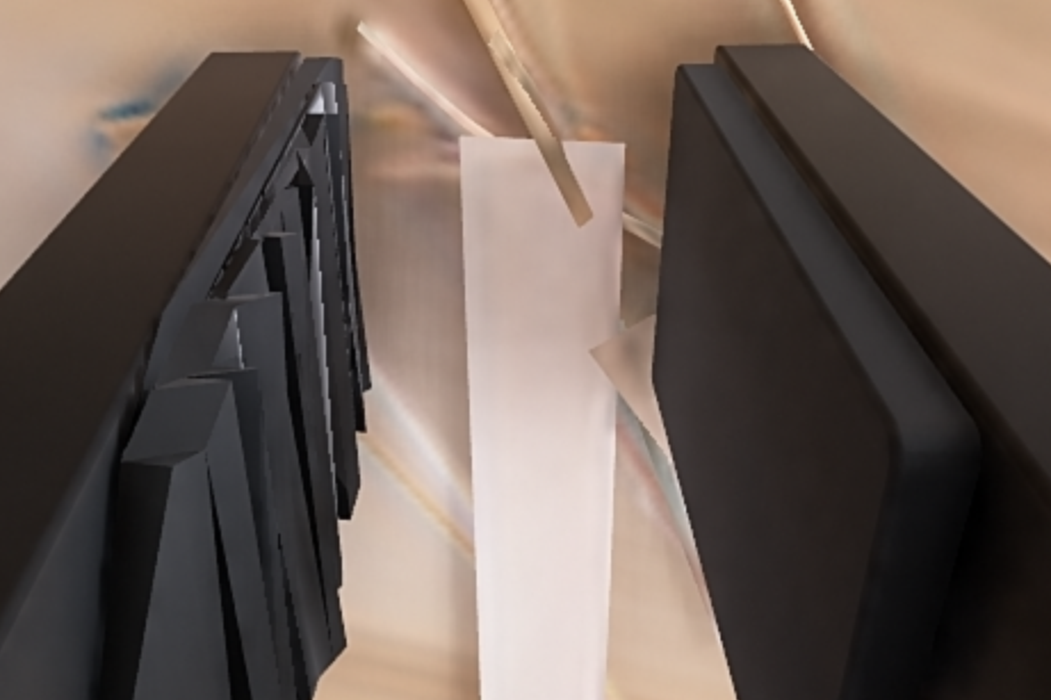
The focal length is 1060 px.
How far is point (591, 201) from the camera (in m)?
0.083
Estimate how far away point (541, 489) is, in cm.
9.7
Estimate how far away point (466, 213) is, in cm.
8.4
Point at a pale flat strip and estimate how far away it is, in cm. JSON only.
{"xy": [520, 254], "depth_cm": 8.6}
